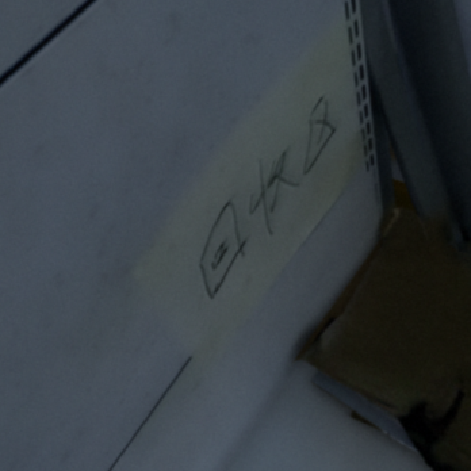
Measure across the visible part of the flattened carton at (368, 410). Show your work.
Physical span ≈ 12.5 cm
Edges: (315, 374), (411, 440)
Apparent span = √((411 - 315)² + (440 - 374)²) = 116 px
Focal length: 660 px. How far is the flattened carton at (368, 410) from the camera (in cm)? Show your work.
Distance from the camera = focal length · physical span / apparent span = 660 · 12.5 / 116 = 71.1 cm
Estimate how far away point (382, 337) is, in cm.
72.9
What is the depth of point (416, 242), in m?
0.801
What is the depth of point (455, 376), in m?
0.691
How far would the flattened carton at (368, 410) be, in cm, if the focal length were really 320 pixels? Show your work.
Distance from the camera = focal length · physical span / apparent span = 320 · 12.5 / 116 = 34.5 cm
